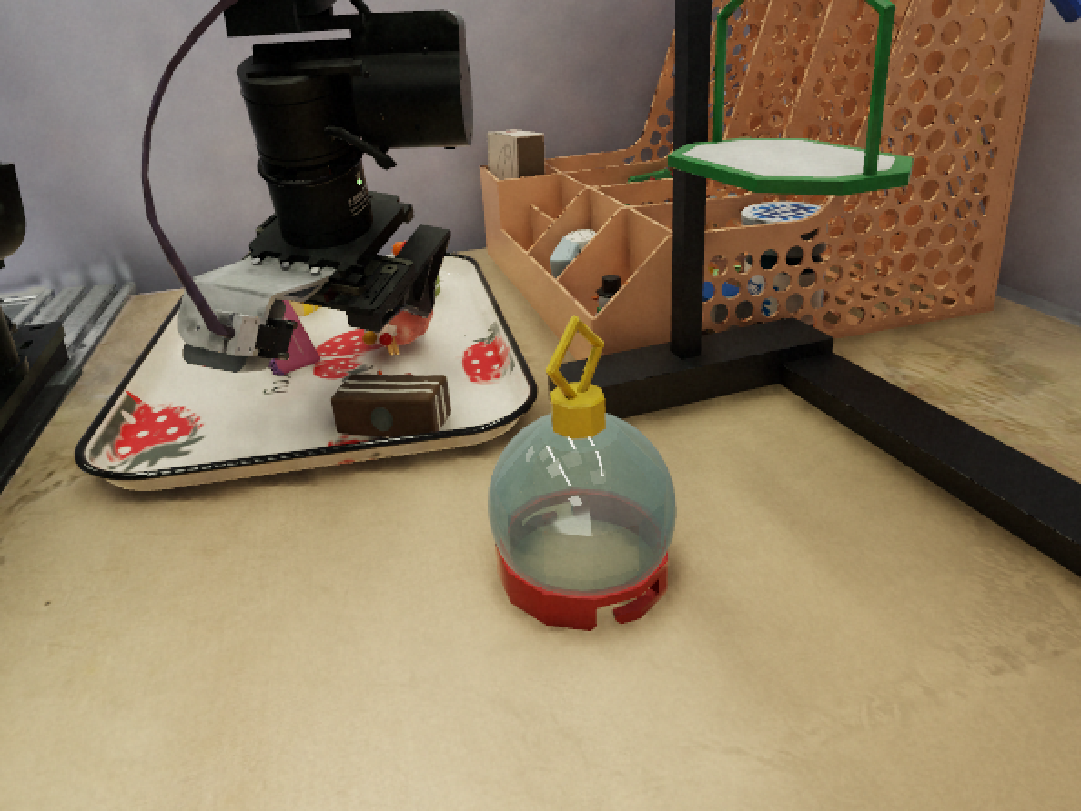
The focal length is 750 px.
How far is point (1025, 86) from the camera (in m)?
0.510
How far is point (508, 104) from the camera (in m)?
0.803
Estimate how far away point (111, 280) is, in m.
0.772
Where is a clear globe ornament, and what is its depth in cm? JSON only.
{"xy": [568, 546], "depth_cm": 28.3}
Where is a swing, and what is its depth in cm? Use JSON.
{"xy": [823, 160], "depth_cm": 33.5}
